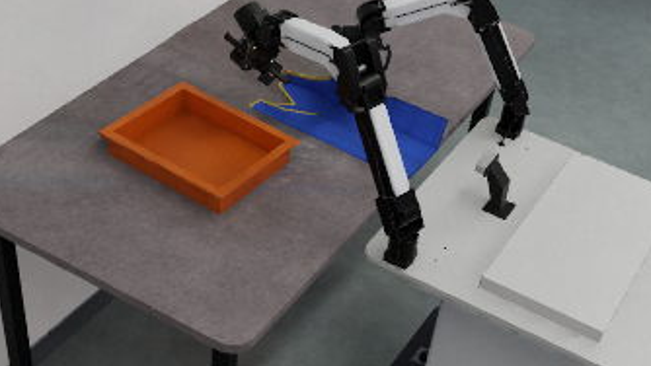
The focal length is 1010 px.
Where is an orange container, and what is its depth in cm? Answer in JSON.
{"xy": [203, 150], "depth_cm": 233.4}
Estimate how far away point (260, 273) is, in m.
2.07
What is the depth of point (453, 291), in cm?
211.2
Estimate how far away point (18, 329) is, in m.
2.44
